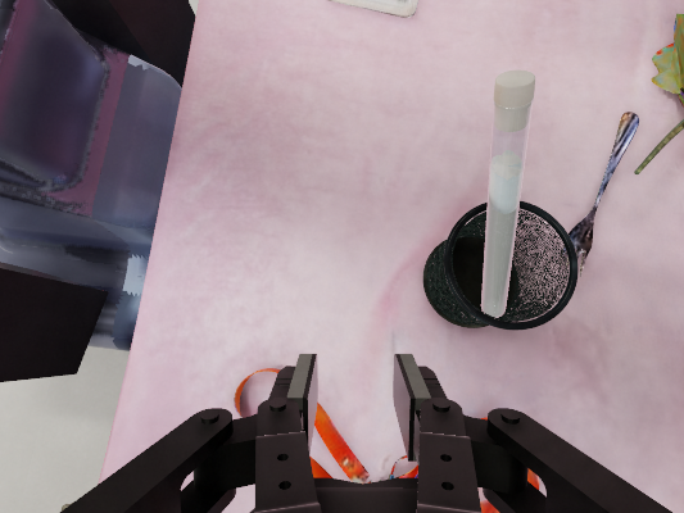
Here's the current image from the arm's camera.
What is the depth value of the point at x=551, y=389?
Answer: 37.1 cm
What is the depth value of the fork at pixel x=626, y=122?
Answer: 41.7 cm
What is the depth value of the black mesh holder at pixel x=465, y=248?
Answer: 39.3 cm
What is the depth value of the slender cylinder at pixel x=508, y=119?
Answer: 23.7 cm
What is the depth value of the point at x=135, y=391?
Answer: 37.6 cm
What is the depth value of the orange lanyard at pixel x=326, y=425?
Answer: 36.5 cm
